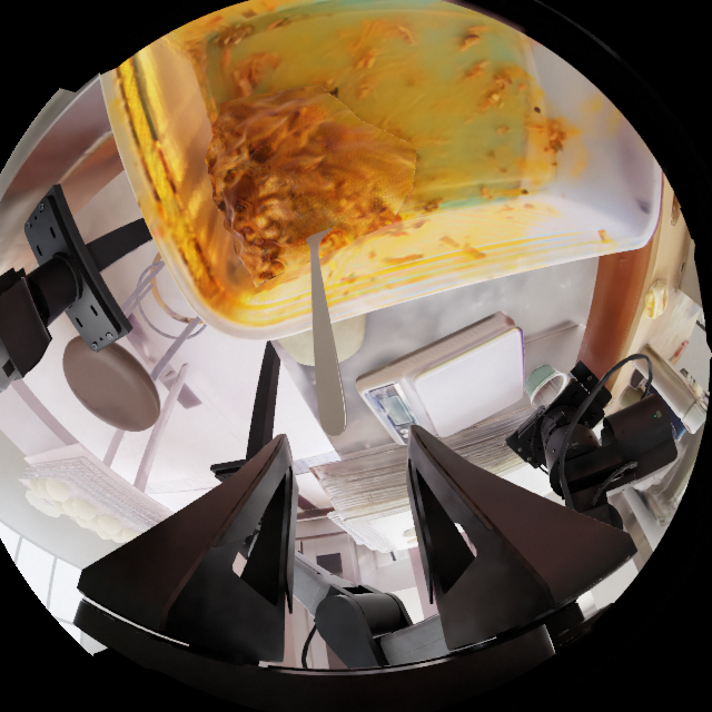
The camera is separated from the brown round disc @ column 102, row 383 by 43 centimeters.
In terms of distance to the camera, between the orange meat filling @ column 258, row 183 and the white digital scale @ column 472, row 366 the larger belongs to the white digital scale.
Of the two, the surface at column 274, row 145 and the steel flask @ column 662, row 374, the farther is the steel flask @ column 662, row 374.
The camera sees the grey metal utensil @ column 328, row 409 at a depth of 13 centimeters.
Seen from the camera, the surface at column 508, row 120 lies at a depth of 17 centimeters.
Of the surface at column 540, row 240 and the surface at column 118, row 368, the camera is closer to the surface at column 540, row 240.
